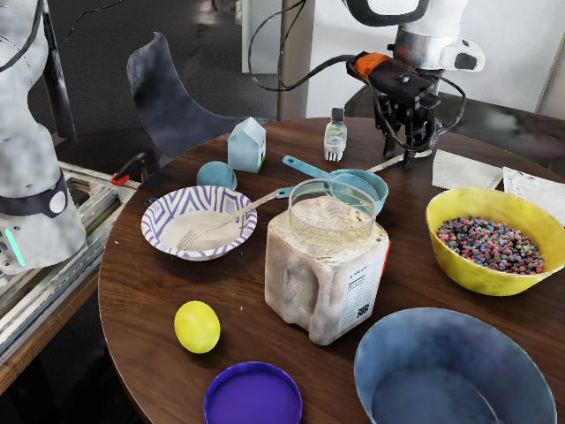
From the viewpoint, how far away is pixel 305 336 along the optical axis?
1.826ft

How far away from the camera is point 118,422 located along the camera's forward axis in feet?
4.81

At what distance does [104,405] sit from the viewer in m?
1.64

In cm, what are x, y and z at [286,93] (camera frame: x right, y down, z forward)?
(1.9, -56.9, 239.9)

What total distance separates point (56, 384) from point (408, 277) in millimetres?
1482

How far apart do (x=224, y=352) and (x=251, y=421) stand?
0.09m

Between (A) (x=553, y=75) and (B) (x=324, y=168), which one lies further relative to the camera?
(A) (x=553, y=75)

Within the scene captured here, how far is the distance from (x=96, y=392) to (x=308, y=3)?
1.71 m

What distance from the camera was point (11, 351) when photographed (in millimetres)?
803

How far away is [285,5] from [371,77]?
1.61 m

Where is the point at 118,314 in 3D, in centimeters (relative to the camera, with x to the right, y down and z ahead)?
(-18.5, 11.6, 56.5)

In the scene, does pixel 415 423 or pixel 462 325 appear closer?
pixel 415 423

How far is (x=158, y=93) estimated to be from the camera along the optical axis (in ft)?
6.68

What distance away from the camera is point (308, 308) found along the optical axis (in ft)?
1.77

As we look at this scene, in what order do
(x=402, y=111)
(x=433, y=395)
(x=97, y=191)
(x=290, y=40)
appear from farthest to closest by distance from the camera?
(x=290, y=40), (x=97, y=191), (x=402, y=111), (x=433, y=395)

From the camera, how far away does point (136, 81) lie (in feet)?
6.33

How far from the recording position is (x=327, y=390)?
0.50 m
